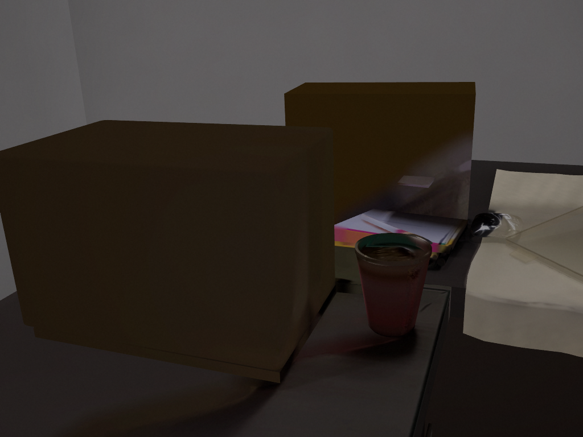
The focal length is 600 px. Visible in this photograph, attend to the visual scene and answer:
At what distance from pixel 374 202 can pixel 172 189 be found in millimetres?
451

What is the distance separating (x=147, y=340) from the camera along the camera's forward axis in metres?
0.628

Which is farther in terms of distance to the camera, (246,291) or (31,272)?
(31,272)

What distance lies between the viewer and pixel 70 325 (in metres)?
0.660

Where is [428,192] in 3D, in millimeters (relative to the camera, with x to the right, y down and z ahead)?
(208, -39, 908)

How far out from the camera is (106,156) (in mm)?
593

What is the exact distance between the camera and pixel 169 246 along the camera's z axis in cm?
57.7

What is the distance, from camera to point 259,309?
0.565 m

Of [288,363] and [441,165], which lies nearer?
[288,363]

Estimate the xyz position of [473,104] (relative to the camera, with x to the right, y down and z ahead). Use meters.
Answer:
(0.257, -0.161, 0.849)

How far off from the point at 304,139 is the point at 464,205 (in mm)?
368

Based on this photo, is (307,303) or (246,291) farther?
(307,303)

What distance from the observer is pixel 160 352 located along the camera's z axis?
0.627 meters

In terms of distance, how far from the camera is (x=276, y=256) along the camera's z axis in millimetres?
547

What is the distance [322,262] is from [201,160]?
0.657 ft

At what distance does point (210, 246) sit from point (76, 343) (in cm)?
22.4

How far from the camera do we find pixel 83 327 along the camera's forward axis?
0.654 m
